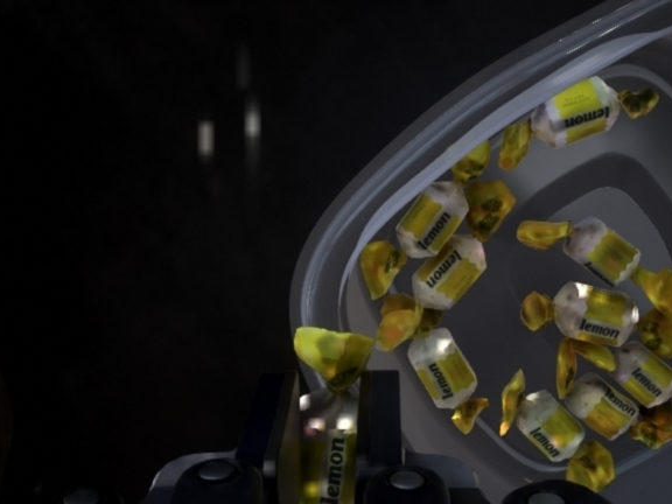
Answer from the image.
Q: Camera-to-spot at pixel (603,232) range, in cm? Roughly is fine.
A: 31 centimeters
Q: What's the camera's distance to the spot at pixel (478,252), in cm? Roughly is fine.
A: 31 centimeters
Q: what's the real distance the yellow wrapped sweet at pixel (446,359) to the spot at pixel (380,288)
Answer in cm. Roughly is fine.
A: 3 centimeters
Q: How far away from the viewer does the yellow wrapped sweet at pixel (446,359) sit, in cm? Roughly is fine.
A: 32 centimeters
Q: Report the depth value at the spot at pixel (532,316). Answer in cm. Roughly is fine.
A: 32 centimeters
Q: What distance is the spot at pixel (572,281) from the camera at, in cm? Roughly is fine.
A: 32 centimeters
